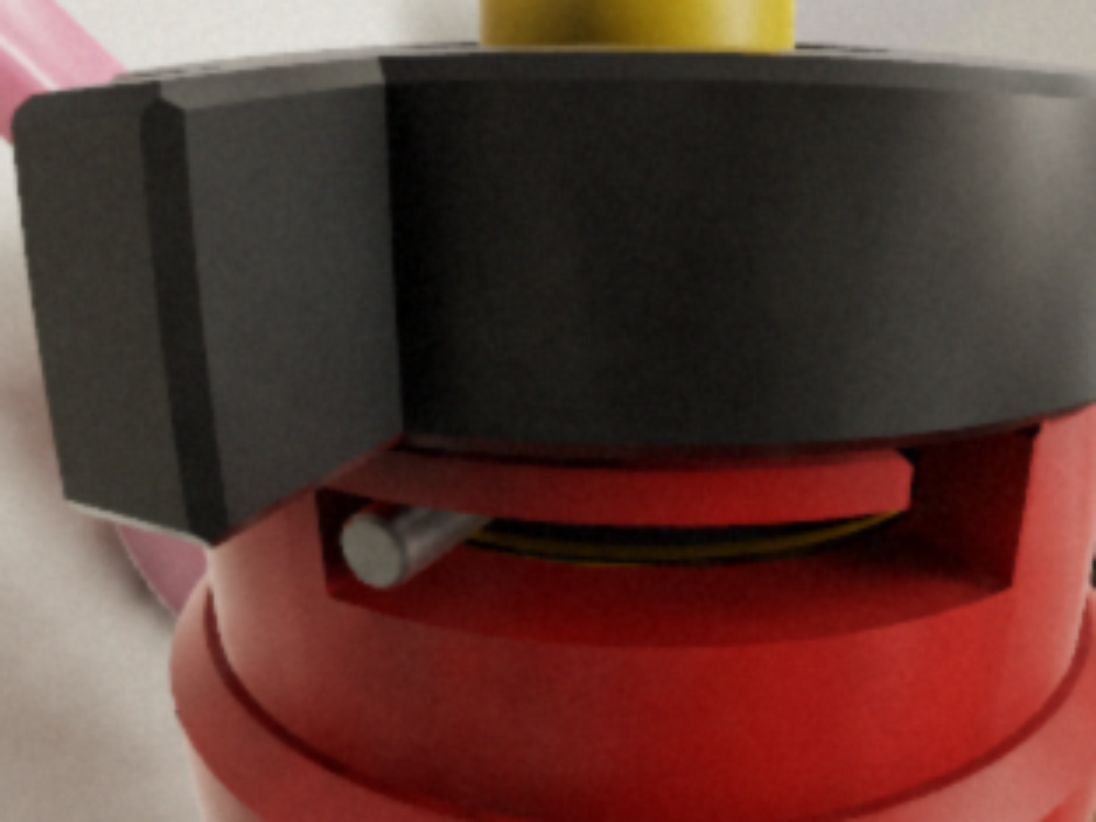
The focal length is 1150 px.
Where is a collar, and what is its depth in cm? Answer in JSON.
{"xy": [593, 285], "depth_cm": 4.2}
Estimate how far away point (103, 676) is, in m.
0.16
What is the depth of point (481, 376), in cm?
4.4
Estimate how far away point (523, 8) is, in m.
0.06
